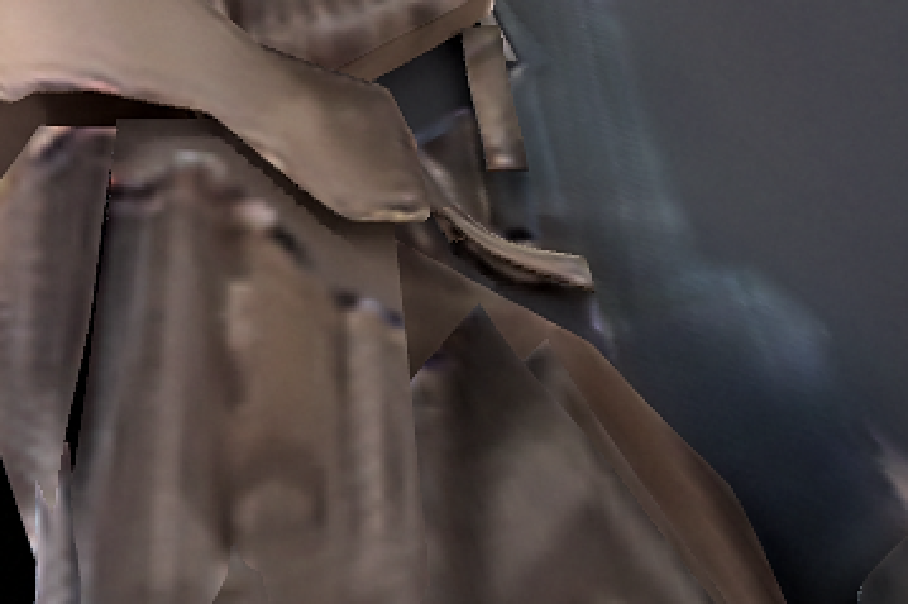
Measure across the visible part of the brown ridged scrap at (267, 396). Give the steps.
Real size ~ 6.7 cm
Edges: (83, 399), (411, 394)
Size in pixels = sqrt((411 - 83)**2 + (399 - 394)**2) = 328 px
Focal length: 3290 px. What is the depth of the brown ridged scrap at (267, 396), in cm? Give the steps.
Depth = focal length * real size / size in pixels = 3290 * 6.7 / 328 = 67.2 cm
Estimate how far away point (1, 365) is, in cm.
65.2
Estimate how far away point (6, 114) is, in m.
0.73
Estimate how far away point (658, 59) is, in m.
0.80
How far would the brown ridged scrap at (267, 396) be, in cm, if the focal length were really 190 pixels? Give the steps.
Depth = focal length * real size / size in pixels = 190 * 6.7 / 328 = 3.9 cm
